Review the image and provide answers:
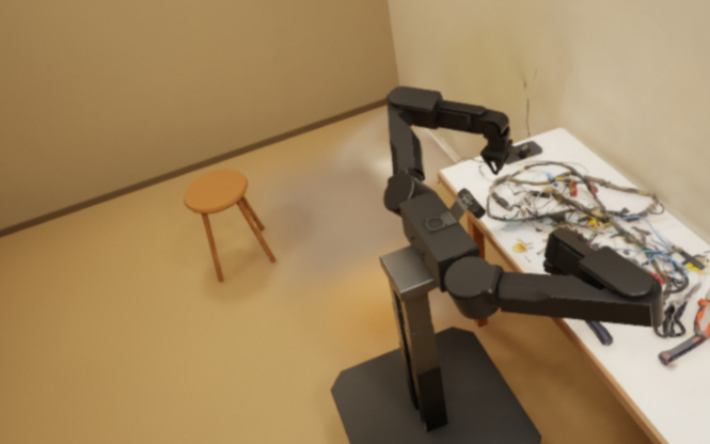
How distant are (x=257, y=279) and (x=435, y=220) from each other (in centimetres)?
174.1

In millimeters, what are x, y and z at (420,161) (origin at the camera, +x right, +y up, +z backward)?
(196, 182, -1785)

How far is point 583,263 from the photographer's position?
1.320 meters

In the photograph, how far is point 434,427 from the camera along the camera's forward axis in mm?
2056

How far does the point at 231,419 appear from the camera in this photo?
2524 mm

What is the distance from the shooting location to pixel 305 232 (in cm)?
334.3

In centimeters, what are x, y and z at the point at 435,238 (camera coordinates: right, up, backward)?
(20.7, -4.3, -152.8)

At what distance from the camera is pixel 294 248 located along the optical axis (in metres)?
3.261

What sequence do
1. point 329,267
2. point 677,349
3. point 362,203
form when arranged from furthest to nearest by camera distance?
1. point 362,203
2. point 329,267
3. point 677,349

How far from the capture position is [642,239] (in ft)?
5.857

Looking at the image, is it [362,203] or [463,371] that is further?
[362,203]

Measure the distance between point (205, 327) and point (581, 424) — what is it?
5.791 ft

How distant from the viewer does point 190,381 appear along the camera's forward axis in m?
2.711

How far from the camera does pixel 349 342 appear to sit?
8.925 feet

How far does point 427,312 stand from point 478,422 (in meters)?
0.630

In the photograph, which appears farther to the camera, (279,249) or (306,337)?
(279,249)

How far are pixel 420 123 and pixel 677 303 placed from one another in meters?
0.907
